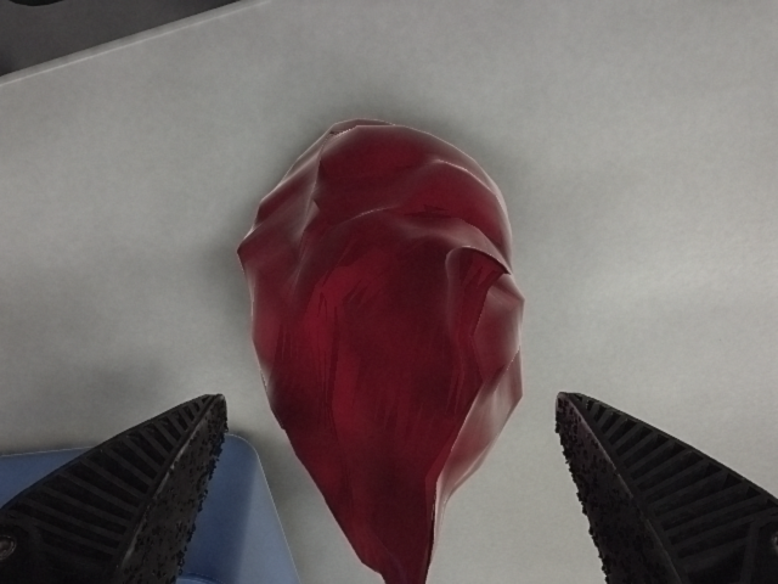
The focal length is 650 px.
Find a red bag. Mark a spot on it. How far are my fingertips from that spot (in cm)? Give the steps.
Where the fingertips would meet: pixel (390, 362), depth ≈ 17.8 cm
Red bag: pixel (354, 257), depth ≈ 13.8 cm
Ahead = object depth - fingertip depth = 13.8 - 17.8 = -4.0 cm
Right of the fingertips ≈ -0.8 cm
Down from the fingertips ≈ -2.7 cm
Total distance = √(ahead² + right² + down²) = √((-4.0)² + (-0.8)² + (-2.7)²) = 4.9 cm
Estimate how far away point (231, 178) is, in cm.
20.2
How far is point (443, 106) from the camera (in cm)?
19.0
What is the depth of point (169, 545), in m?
0.131
